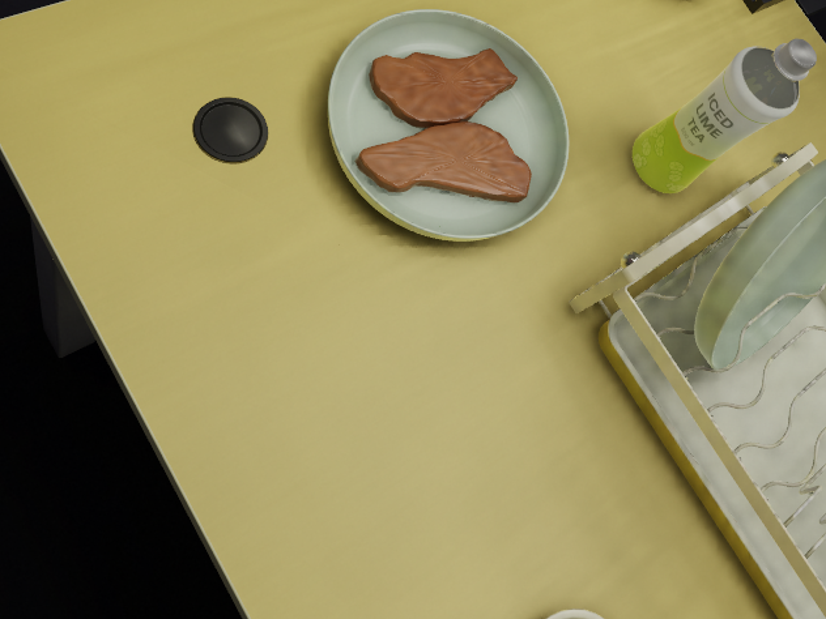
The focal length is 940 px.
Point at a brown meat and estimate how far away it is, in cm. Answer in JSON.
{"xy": [416, 81], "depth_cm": 77.1}
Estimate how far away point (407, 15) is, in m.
0.778
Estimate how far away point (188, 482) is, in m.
0.603
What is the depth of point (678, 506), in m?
0.735
